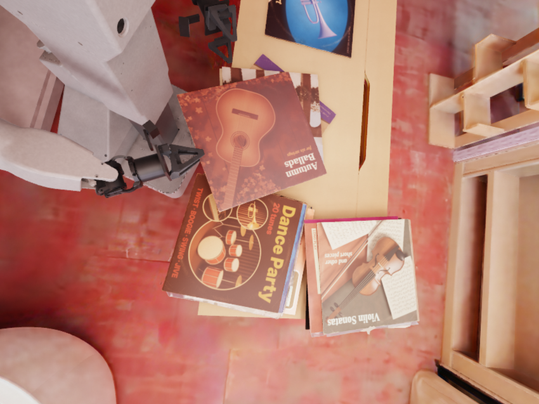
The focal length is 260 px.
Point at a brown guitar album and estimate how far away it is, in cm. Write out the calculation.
Location: (273, 134)
Edge pixels: (233, 83), (273, 193)
Size in pixels = √((273 − 233)² + (193 − 83)²) = 117 px
Physical size ≈ 31.2 cm
Depth = focal length × physical size / size in pixels = 260 × 31.2 / 117 = 69.3 cm
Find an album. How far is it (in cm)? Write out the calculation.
Location: (210, 267)
Edge pixels: (179, 231), (289, 263)
Size in pixels = √((289 − 179)² + (263 − 231)²) = 115 px
Physical size ≈ 31.2 cm
Depth = focal length × physical size / size in pixels = 260 × 31.2 / 115 = 70.5 cm
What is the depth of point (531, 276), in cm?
147.9
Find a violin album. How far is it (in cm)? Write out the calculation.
Location: (363, 283)
Edge pixels: (363, 220), (370, 330)
Size in pixels = √((370 − 363)² + (330 − 220)²) = 110 px
Physical size ≈ 32.0 cm
Depth = focal length × physical size / size in pixels = 260 × 32.0 / 110 = 75.6 cm
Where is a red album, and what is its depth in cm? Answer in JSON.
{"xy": [316, 292], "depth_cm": 73.1}
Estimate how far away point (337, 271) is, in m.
0.748
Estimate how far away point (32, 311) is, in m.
1.247
